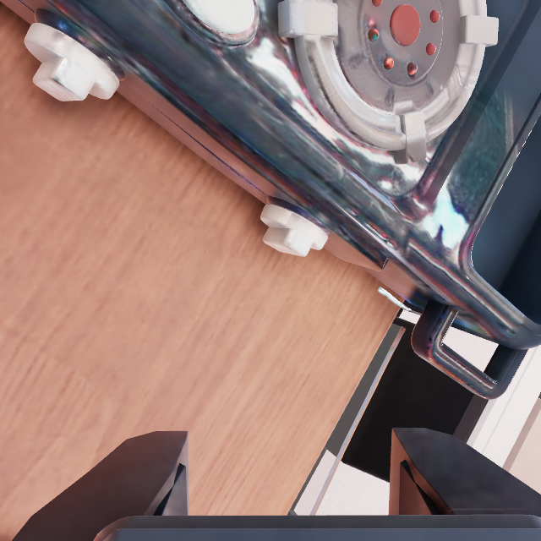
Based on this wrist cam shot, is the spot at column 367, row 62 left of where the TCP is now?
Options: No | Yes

No

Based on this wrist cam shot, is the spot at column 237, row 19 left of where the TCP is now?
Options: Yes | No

Yes

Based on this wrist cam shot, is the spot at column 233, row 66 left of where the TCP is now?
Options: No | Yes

Yes

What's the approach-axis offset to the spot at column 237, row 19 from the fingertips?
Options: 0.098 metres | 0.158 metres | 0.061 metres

0.061 metres

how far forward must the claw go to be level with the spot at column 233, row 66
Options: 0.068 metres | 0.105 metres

0.068 metres

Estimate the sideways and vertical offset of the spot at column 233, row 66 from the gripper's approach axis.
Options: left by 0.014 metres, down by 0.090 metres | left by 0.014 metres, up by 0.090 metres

left by 0.014 metres, up by 0.090 metres

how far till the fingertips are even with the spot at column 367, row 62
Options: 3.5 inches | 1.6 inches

3.5 inches

